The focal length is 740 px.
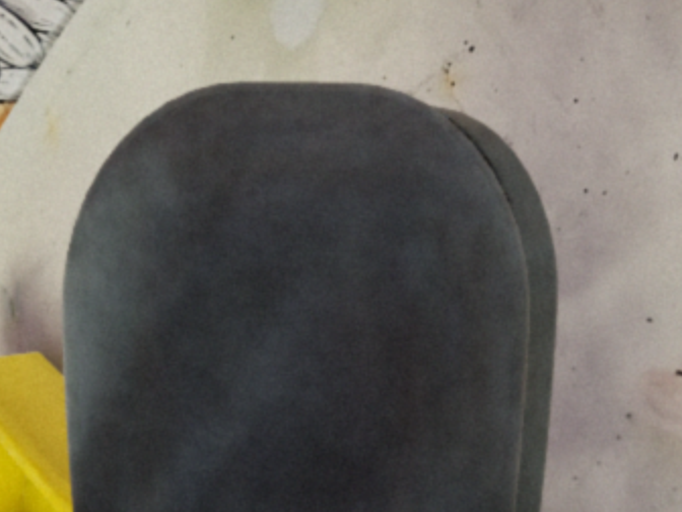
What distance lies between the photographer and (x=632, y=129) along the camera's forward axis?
0.776 ft

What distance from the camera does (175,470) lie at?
0.082 m

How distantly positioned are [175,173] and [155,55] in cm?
34.6

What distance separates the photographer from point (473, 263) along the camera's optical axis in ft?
0.274

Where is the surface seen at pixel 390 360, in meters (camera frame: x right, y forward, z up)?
(0.006, 0.082, -0.012)

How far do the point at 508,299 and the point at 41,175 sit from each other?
1.542 ft

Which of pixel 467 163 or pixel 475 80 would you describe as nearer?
pixel 467 163

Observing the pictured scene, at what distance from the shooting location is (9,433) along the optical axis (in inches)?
15.27

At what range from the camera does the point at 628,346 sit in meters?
0.243

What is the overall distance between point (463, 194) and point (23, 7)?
473mm

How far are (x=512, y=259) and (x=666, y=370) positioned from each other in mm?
177

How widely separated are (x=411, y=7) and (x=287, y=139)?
0.229 meters

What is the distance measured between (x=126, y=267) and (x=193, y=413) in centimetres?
1.8

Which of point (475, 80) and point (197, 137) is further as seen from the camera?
point (475, 80)

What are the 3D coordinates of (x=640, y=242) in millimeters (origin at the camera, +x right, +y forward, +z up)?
(102, 238, 3)

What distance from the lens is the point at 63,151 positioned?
469mm

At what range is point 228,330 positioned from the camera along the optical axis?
0.081 meters

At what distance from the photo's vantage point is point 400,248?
81mm

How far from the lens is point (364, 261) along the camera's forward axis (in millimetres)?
81

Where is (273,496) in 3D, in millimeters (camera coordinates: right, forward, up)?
(-8, 83, -28)
